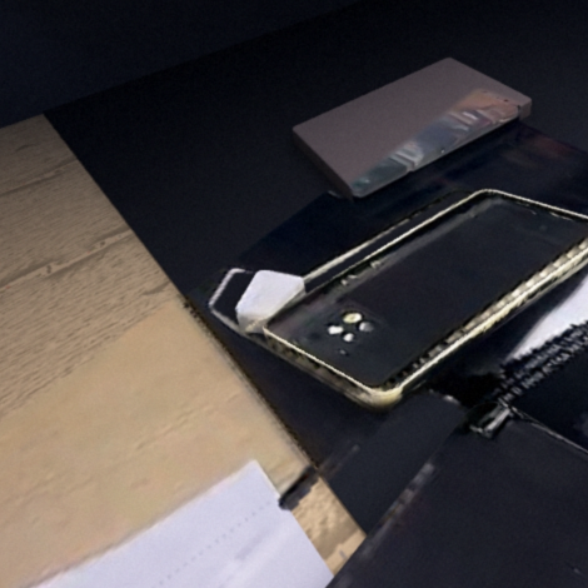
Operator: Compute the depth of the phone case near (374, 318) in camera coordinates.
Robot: 299 mm
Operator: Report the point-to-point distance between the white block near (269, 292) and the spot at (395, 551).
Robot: 150 mm
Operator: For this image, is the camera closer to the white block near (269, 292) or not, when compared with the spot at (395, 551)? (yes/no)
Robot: no
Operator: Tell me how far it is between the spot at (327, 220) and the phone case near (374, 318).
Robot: 102 mm
